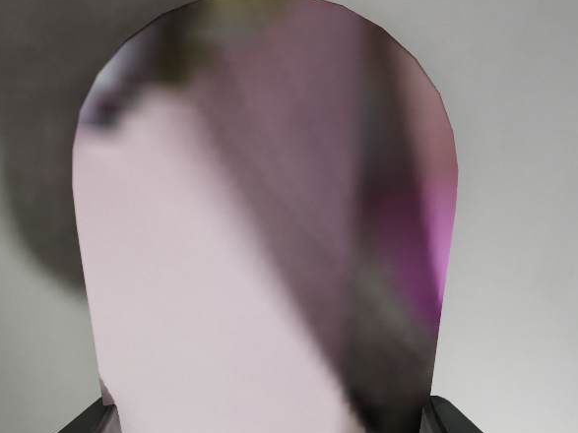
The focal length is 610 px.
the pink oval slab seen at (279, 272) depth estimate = 8 centimeters
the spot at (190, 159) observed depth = 7 centimeters
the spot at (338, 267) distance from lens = 8 centimeters
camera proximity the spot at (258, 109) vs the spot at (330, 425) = the spot at (258, 109)
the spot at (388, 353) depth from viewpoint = 9 centimeters
